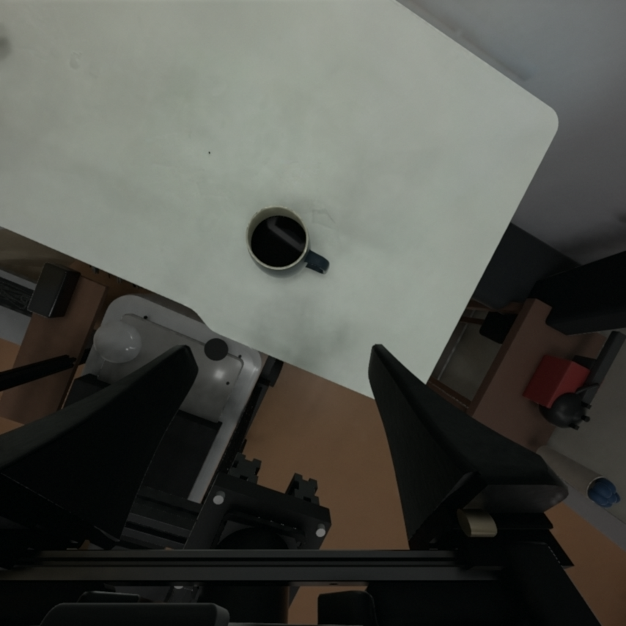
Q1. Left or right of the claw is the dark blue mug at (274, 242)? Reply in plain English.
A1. Aligning the TCP with the dark blue mug at (274, 242) requires a shift to the left.

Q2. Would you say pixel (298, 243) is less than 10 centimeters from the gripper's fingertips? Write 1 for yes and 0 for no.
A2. 0

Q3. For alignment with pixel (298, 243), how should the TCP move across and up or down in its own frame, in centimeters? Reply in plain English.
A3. The alignment correction needed for pixel (298, 243) in the tool frame is 0.4 centimeters to the left and 2.0 centimeters up.

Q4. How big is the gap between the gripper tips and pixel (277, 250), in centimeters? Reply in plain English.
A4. The straight-line distance between the gripper tips and pixel (277, 250) is 20.7 centimeters.

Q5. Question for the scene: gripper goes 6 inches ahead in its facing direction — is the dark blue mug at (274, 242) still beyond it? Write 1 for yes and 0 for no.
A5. 1

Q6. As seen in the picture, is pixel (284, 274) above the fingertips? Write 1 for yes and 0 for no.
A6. 1.

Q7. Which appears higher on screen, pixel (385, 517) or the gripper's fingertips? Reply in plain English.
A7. The gripper's fingertips are higher in the picture.

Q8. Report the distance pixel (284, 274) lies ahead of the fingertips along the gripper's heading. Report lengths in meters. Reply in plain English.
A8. In the pointing direction, the distance still to close between the jaws and pixel (284, 274) is 0.177 meters.

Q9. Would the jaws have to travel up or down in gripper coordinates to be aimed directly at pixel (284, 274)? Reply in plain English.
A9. In gripper coordinates, pointing straight at pixel (284, 274) requires the gripper to move down.

